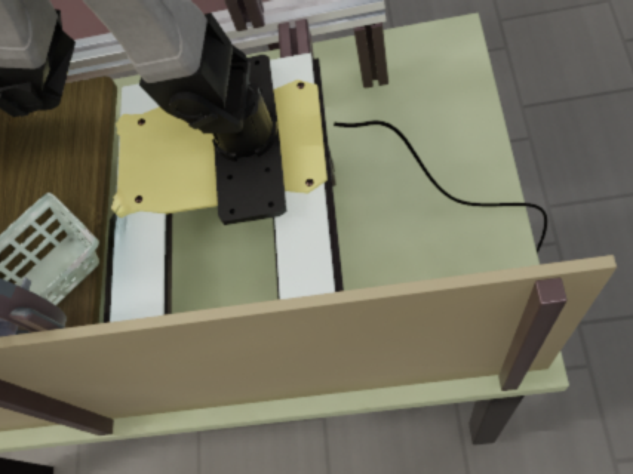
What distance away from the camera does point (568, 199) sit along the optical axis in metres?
1.663

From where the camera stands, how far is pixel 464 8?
1.959 m

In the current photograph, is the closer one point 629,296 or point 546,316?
point 546,316

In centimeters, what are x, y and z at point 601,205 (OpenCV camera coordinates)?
(70.3, -7.9, 164.3)

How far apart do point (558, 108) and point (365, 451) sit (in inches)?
40.22

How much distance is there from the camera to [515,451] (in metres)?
1.448

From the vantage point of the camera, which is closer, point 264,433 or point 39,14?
point 39,14

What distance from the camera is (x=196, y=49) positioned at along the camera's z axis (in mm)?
557

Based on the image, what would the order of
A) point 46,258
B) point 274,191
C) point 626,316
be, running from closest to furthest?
point 274,191
point 46,258
point 626,316

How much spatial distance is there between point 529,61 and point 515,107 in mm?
158

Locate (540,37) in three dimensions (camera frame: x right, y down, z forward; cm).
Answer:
(63.1, -56.2, 187.3)

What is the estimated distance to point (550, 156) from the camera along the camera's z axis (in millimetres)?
1719

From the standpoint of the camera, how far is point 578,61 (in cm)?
182.0

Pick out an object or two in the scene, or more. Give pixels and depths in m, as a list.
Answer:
- white basket (67,256): 0.815 m

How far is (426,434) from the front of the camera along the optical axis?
1491 millimetres

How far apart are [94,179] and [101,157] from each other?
33 millimetres

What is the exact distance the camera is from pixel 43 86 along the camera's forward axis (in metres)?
0.592

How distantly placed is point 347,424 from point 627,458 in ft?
1.969
